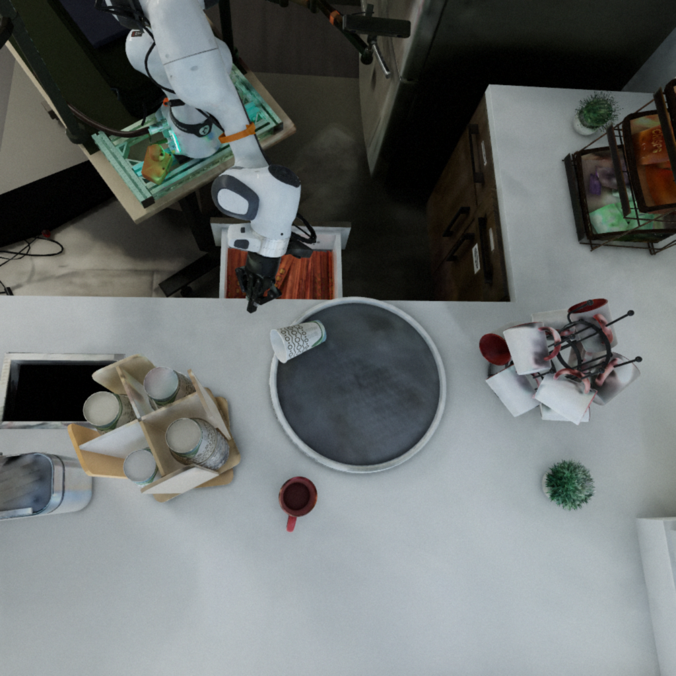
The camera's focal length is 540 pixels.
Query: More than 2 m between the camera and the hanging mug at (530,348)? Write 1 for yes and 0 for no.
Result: 0
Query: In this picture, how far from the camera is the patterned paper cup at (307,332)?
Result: 1.34 m
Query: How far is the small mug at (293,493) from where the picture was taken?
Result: 1.32 m
